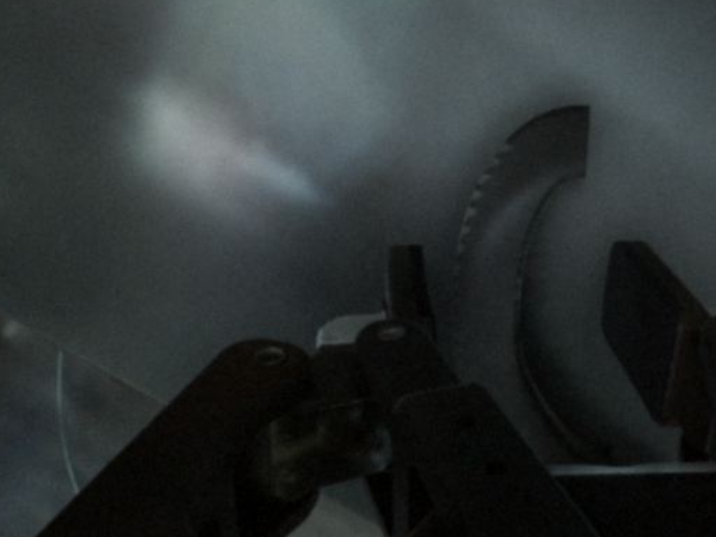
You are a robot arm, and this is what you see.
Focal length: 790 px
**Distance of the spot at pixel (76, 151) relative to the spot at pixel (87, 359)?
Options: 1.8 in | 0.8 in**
1.8 in

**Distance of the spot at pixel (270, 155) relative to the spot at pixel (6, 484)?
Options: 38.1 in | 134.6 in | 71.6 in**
38.1 in

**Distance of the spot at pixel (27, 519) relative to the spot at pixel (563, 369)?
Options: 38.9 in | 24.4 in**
38.9 in

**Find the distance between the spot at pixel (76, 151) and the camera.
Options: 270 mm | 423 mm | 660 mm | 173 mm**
173 mm

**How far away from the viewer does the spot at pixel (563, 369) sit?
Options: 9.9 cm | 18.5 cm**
18.5 cm

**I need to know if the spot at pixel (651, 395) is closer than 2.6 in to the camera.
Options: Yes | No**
No

